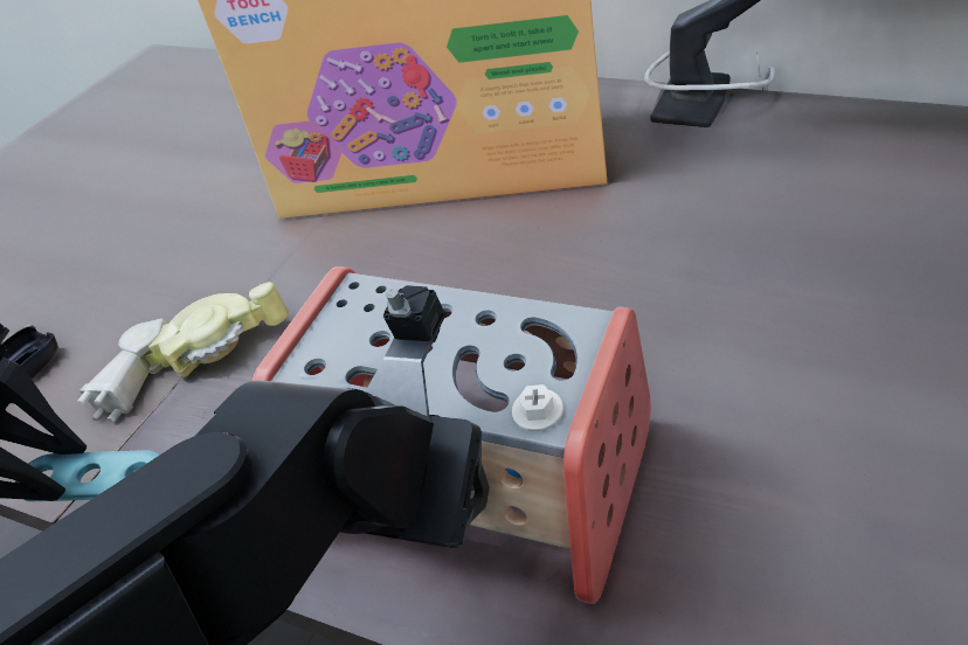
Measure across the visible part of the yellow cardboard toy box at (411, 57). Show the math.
True size: about 38.2 cm
Opposite edges: (228, 80), (593, 35)
Size in pixels = sqrt((593 - 228)^2 + (80 - 35)^2) = 368 px
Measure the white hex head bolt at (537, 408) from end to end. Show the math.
True size: about 2.9 cm
Opposite edges: (524, 429), (550, 390)
Size in pixels = sqrt((550 - 524)^2 + (429 - 390)^2) = 47 px
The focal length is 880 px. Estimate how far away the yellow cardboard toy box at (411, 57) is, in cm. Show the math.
Distance from the camera = focal length * true size / size in pixels = 880 * 38.2 / 368 = 91.3 cm
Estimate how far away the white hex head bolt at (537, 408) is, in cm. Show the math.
Distance from the camera = focal length * true size / size in pixels = 880 * 2.9 / 47 = 54.3 cm
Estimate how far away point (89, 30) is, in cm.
160.0
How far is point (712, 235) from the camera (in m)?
0.914
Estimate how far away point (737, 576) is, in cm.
62.0
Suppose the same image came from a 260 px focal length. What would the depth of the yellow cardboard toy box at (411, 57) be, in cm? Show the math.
Distance from the camera = focal length * true size / size in pixels = 260 * 38.2 / 368 = 27.0 cm
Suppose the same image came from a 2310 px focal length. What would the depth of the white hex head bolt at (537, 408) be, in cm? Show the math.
Distance from the camera = focal length * true size / size in pixels = 2310 * 2.9 / 47 = 142.5 cm
